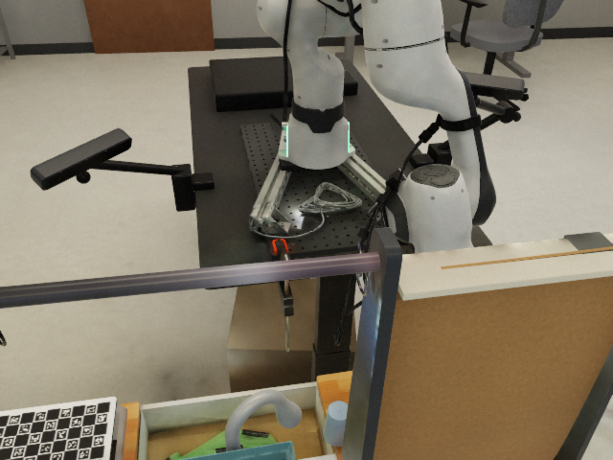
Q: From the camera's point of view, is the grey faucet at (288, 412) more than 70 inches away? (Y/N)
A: N
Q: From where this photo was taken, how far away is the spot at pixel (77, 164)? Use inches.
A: 33.8
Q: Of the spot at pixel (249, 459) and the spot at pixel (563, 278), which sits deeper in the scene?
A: spot at pixel (249, 459)
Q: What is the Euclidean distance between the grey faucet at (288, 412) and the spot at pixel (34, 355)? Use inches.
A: 52.7
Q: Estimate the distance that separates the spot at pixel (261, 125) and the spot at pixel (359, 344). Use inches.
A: 40.0
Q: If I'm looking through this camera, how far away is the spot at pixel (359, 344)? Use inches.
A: 24.7
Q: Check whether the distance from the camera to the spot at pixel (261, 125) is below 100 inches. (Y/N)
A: Y
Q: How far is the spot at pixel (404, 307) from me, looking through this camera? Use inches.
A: 22.4
